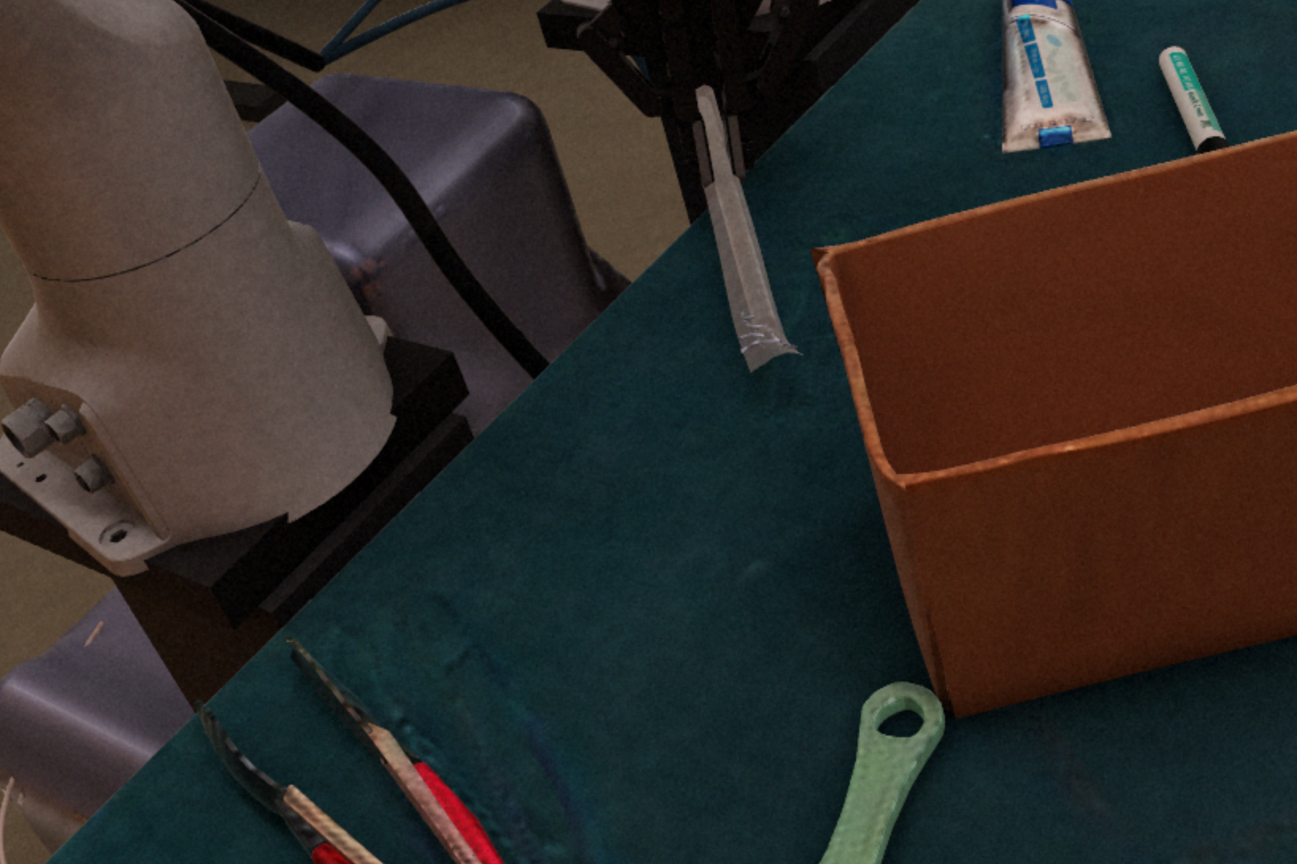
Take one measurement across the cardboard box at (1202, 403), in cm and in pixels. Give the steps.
Actual span ≈ 17.8 cm
Edge pixels: (1145, 168), (1261, 643)
Span in pixels = √((1261 − 1145)² + (643 − 168)²) = 489 px
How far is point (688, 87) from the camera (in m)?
0.837
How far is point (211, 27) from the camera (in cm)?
80.0
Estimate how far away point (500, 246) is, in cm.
99.9
